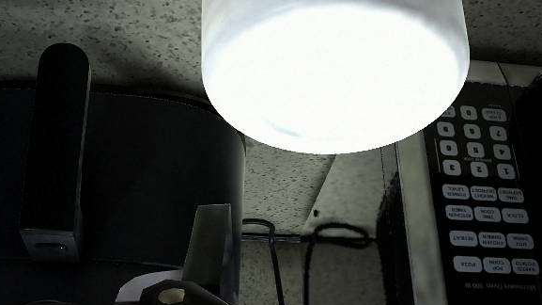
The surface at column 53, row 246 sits 44.7 centimeters from the camera.
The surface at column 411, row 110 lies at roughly 22.4 centimeters from the camera.
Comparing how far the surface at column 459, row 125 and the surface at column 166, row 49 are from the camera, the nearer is the surface at column 459, row 125.
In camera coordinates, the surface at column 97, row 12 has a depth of 49.3 centimeters.
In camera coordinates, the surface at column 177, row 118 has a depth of 54.1 centimeters.
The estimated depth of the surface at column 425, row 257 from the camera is 40.6 centimeters.
